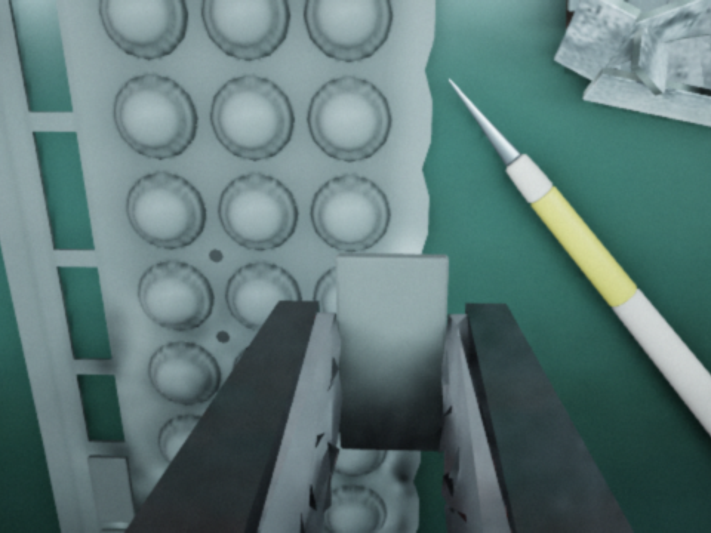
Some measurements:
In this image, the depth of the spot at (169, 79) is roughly 15 cm.
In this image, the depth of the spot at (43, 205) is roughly 16 cm.
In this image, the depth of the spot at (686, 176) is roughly 15 cm.
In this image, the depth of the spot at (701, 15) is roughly 13 cm.
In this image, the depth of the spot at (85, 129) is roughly 16 cm.
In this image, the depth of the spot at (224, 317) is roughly 17 cm.
